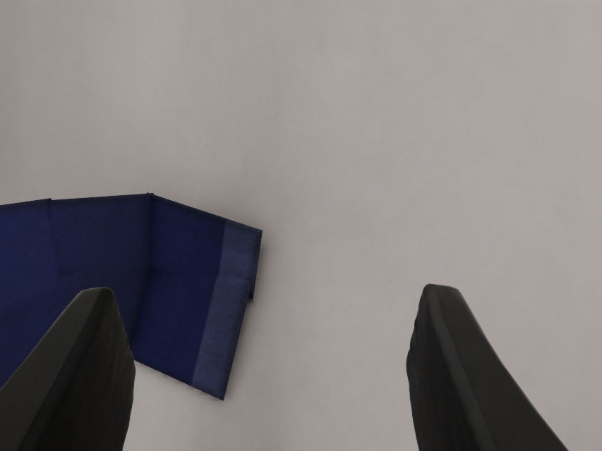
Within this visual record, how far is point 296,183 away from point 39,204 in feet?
0.489

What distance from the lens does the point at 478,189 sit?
36.6 centimetres

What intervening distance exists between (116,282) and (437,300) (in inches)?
13.08

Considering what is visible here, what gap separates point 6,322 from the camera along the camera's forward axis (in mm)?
335

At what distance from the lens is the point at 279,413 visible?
394mm

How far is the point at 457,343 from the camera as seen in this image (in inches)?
3.64

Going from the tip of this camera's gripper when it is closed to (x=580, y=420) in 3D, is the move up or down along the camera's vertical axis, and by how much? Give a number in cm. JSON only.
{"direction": "down", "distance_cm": 7.5}

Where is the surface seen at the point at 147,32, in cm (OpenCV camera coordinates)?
(-11.3, -14.3, 50.7)

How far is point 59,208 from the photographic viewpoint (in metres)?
0.356

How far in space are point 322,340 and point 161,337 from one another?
109 millimetres

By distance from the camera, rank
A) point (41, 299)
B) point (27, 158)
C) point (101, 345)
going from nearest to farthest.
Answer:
point (101, 345) → point (41, 299) → point (27, 158)

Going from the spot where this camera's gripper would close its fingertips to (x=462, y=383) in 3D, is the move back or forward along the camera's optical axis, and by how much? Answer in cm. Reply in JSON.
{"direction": "back", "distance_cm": 2.6}

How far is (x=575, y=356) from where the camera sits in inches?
12.89

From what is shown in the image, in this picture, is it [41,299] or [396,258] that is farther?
[396,258]

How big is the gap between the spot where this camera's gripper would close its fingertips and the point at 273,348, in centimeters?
29.8

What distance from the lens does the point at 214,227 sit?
41.3 cm

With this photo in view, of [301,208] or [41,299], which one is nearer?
[41,299]

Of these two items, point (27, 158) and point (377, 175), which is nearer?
point (377, 175)

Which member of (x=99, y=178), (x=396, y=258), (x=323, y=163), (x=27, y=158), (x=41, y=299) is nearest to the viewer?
(x=41, y=299)

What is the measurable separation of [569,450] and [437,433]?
260 millimetres

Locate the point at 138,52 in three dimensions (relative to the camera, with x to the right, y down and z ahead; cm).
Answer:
(-12.0, -12.8, 50.7)

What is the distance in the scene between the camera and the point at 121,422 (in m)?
0.109

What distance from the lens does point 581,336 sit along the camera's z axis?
328 mm

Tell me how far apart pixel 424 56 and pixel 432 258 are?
0.388 ft

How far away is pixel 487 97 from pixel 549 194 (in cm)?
6.5

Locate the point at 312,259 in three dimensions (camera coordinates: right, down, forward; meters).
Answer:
(0.007, 0.020, 0.404)

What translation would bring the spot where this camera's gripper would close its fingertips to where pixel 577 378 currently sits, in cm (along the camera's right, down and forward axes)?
(13.6, 5.6, 21.3)
